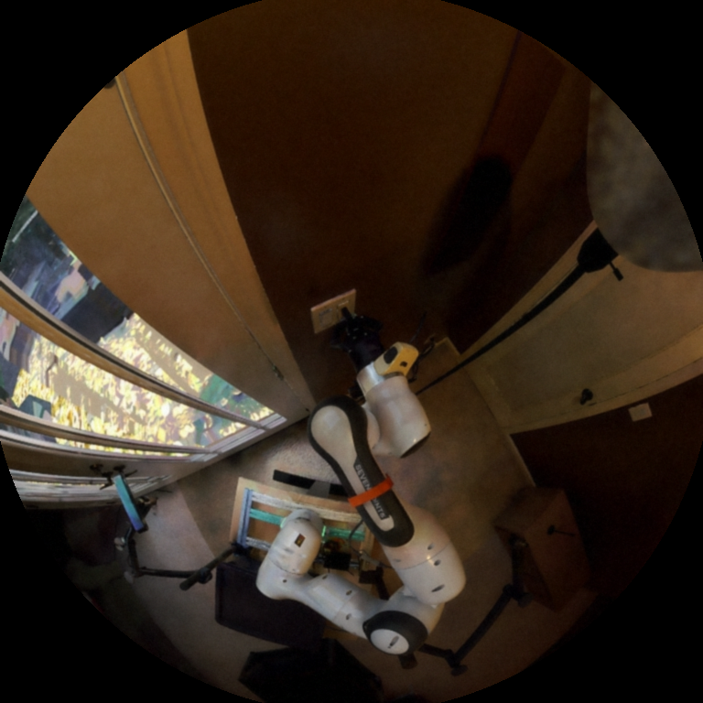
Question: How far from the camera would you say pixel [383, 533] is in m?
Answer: Close to 0.286 metres.

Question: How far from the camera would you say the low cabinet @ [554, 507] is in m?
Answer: Close to 1.059 metres.

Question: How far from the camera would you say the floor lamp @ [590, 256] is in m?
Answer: Close to 0.198 metres.

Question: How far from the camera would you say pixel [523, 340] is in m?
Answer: Close to 1.177 metres.

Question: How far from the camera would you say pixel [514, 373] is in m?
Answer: Close to 1.346 metres.

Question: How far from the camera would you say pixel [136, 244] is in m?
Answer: Close to 0.196 metres.

